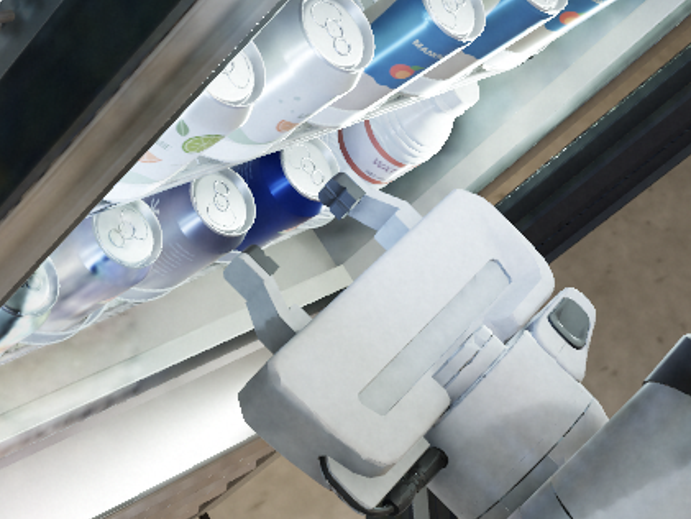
- Depth of the spot at pixel (581, 316) from the viewer? (in m) Roughly is fine.
= 0.9
- Depth of the spot at pixel (562, 43) from the viewer? (in m) Roughly is fine.
= 1.4
- Depth of the spot at pixel (402, 449) from the viewer? (in m) Roughly is fine.
= 0.9
- Depth of the spot at pixel (361, 156) from the viewer? (in m) Roughly is fine.
= 1.4
- Depth of the spot at pixel (335, 252) from the viewer? (in m) Roughly is fine.
= 1.6
